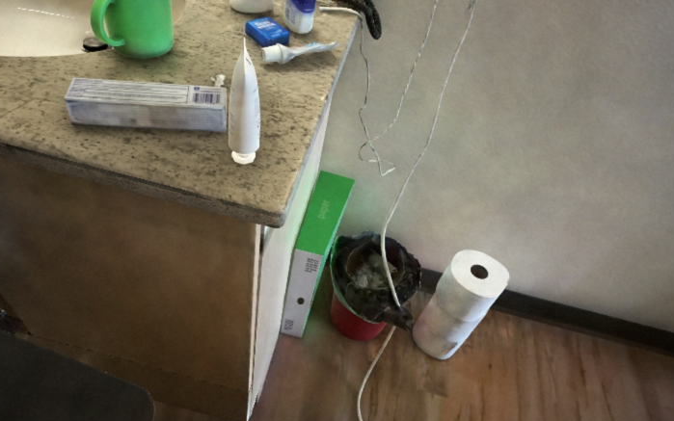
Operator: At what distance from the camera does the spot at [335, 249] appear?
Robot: 113 cm
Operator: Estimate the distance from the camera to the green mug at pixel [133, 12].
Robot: 47 cm
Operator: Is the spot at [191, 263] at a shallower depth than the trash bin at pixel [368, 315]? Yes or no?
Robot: Yes
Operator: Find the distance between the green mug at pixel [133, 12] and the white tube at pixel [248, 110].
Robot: 21 cm
